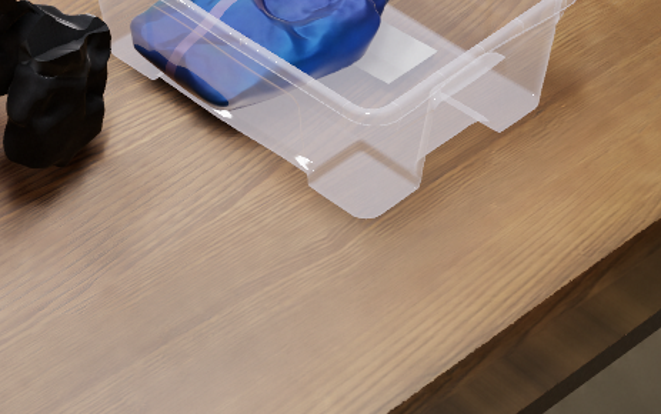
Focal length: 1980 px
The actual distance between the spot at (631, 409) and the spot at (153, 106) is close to 1.0m.
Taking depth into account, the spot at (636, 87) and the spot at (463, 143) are 0.2m apart.
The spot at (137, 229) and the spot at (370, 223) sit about 0.2m from each other.
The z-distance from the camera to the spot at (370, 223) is 1.7m.
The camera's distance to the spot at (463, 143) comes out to 1.8m.
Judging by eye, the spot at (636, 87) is 1.8m from the camera.
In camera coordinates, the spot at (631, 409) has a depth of 2.6m.
